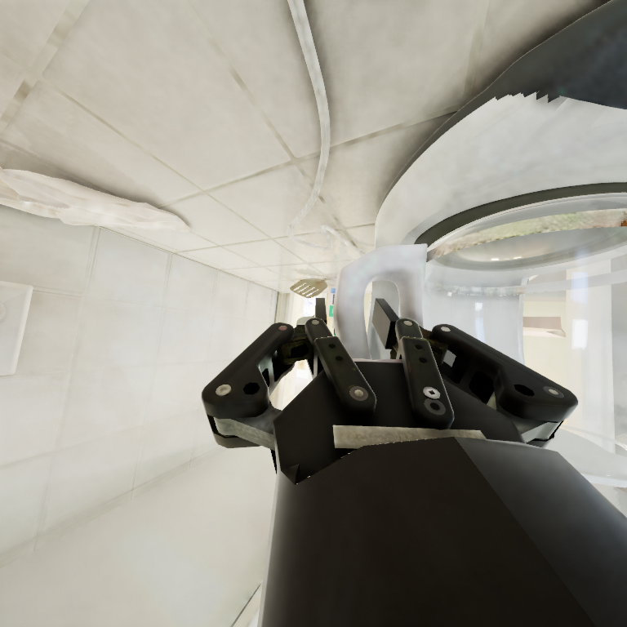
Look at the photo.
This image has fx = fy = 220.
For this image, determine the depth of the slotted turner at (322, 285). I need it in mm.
Its depth is about 546 millimetres.
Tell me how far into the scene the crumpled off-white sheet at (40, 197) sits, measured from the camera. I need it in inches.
About 8.2 inches.
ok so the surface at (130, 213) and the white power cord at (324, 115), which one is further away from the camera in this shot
Looks like the surface at (130, 213).
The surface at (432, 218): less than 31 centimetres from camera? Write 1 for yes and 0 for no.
1
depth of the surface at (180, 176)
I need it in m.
Approximately 0.205 metres.
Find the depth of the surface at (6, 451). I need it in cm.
The depth is 27.2 centimetres.
